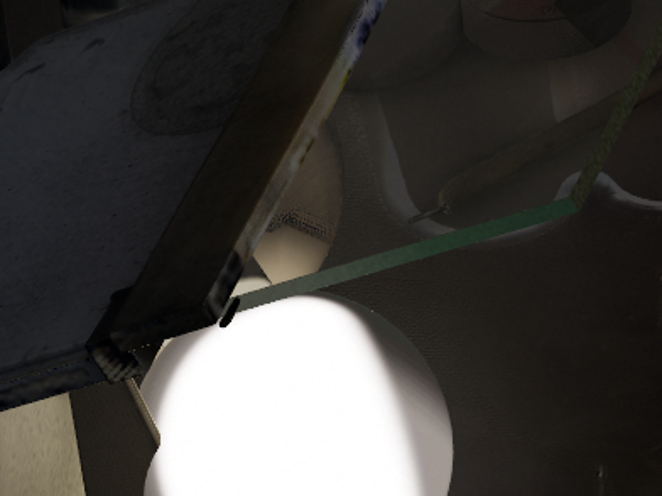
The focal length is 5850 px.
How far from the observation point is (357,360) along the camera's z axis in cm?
153.9

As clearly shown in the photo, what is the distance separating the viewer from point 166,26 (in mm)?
1424

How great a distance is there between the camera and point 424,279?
6.295ft

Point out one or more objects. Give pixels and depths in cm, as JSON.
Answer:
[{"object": "polishing machine shield", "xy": [370, 90], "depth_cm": 134.3}]

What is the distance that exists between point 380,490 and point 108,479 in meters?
0.07

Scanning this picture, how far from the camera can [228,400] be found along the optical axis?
5.025ft

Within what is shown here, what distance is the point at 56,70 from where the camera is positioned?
143.9 cm

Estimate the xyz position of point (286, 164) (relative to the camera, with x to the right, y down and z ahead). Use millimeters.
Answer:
(-10, -19, 1311)

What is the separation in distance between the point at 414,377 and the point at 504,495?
0.903 feet

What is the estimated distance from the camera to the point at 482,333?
1891mm

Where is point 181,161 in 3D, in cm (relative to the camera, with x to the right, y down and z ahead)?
(-3.4, -2.0, 134.9)

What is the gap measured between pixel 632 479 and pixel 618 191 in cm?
15.8

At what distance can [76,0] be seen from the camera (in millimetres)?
1596

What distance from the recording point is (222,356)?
5.050 ft
